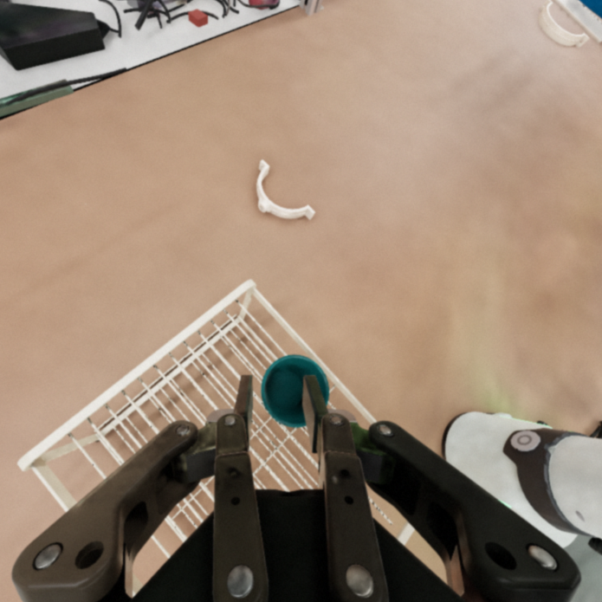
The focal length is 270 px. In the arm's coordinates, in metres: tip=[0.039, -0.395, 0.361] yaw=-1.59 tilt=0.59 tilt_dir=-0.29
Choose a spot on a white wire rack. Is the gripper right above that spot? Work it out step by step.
White wire rack: pixel (51, 481)
Going straight down, the gripper lands at: (239, 388)
Error right in the picture ≈ -0.174 m
Error up in the picture ≈ -0.077 m
Picture right, in the arm's axes = (cos(yaw), sin(yaw)) = (cos(-1.59), sin(-1.59)) = (-0.019, -1.000)
Picture up, in the arm's axes = (-sin(yaw), cos(yaw)) = (1.000, -0.019)
Move = error right * picture right + error up * picture up = -0.174 * (-0.019, -1.000) + (-0.077) * (1.000, -0.019) = (-0.074, 0.175) m
New position = tip + move = (0.039, -0.395) + (-0.074, 0.175) = (-0.035, -0.220) m
Distance to move = sqrt((-0.074)^2 + 0.175^2) = 0.190 m
Lined up (within 0.02 m)? 0.190 >= 0.02, so no
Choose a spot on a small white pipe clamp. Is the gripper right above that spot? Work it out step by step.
Small white pipe clamp: pixel (277, 210)
Going straight down, the gripper lands at: (239, 388)
Error right in the picture ≈ 0.062 m
Error up in the picture ≈ 0.329 m
Picture right, in the arm's axes = (cos(yaw), sin(yaw)) = (cos(-1.59), sin(-1.59)) = (-0.019, -1.000)
Picture up, in the arm's axes = (-sin(yaw), cos(yaw)) = (1.000, -0.019)
Move = error right * picture right + error up * picture up = 0.062 * (-0.019, -1.000) + 0.329 * (1.000, -0.019) = (0.328, -0.068) m
New position = tip + move = (0.039, -0.395) + (0.328, -0.068) = (0.367, -0.463) m
Distance to move = sqrt(0.328^2 + (-0.068)^2) = 0.335 m
Lined up (within 0.02 m)? 0.335 >= 0.02, so no
